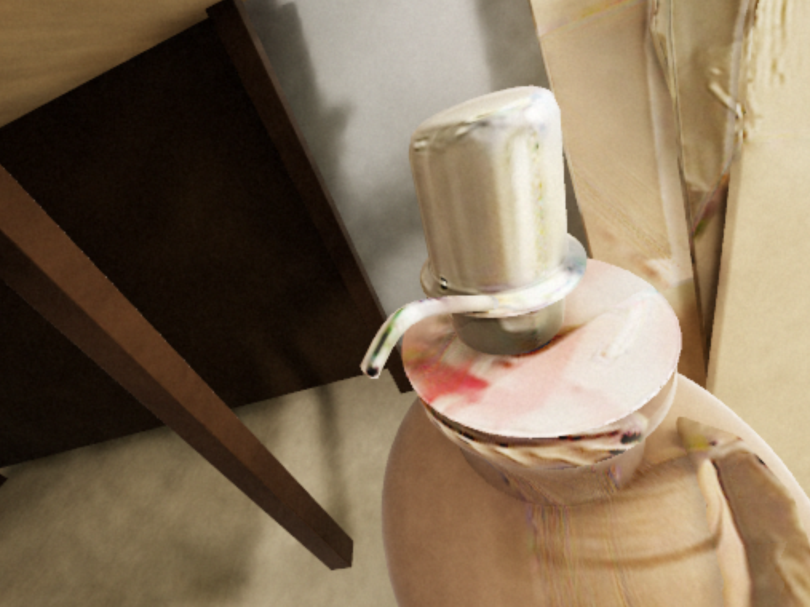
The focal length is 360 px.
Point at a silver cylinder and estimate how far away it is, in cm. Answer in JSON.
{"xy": [497, 213], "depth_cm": 14.8}
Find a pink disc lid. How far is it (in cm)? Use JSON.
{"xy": [572, 379], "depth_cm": 16.9}
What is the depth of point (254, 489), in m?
0.46
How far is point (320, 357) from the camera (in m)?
0.85
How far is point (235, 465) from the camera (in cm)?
42.7
